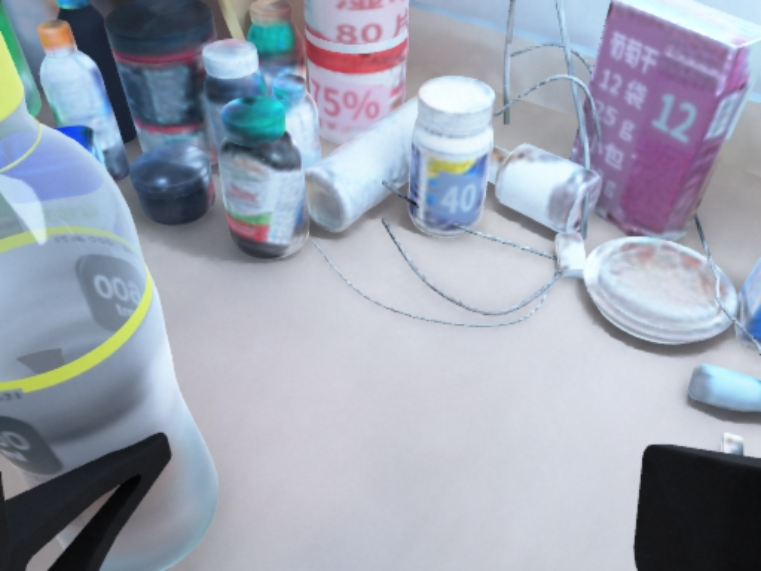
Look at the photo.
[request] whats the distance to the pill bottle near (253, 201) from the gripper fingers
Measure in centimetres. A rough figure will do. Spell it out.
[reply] thirty-eight centimetres
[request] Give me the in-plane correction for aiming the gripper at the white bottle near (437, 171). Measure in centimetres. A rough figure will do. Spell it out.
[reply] right five centimetres / up two centimetres
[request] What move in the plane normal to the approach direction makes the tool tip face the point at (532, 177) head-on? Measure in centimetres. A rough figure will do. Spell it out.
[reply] right twelve centimetres / up two centimetres
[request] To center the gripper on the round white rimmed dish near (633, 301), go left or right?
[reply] right
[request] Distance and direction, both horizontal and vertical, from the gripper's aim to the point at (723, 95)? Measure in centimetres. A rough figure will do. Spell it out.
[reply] right twenty-two centimetres / up seven centimetres
